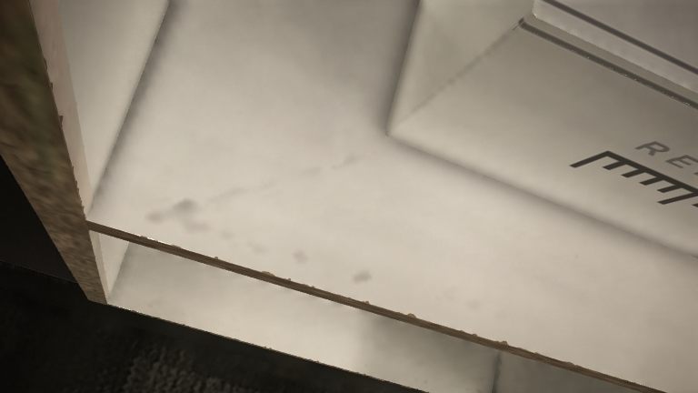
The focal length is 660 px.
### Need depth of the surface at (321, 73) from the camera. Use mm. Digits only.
183

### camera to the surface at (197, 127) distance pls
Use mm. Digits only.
168

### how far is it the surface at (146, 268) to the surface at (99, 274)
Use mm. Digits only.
181

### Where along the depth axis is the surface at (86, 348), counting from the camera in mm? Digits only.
875

